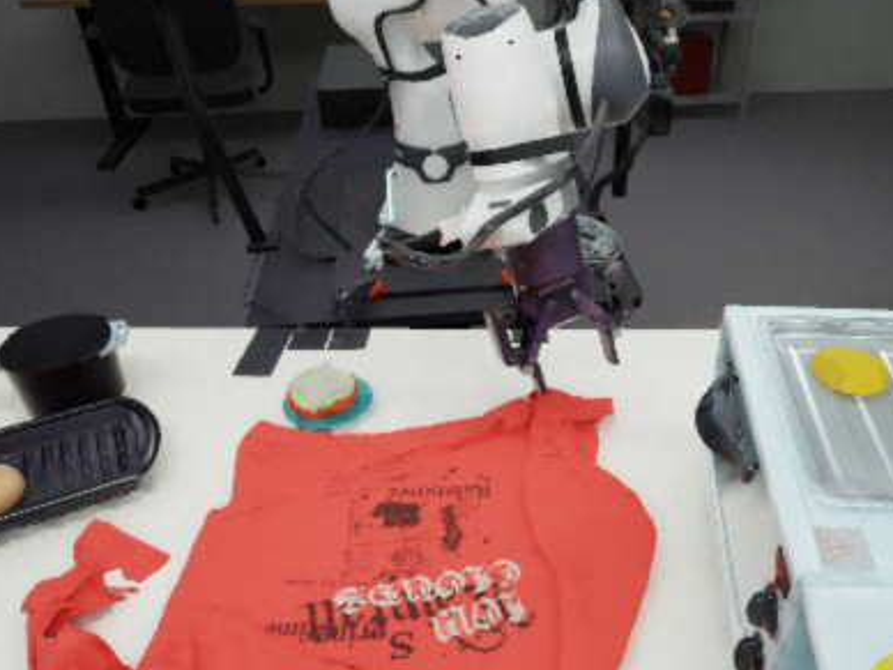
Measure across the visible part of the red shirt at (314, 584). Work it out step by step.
Real size ~ 53.2 cm
Edge pixels: (35, 584), (646, 584)
Apparent size = 646 - 35 = 611 px
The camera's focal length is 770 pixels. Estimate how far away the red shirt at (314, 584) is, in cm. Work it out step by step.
Distance from the camera = focal length * real size / apparent size = 770 * 53.2 / 611 = 67.0 cm
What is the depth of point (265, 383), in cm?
93.3
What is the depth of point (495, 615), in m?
0.66
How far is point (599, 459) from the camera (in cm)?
82.9
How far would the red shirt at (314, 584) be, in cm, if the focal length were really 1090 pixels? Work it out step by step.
Distance from the camera = focal length * real size / apparent size = 1090 * 53.2 / 611 = 94.9 cm
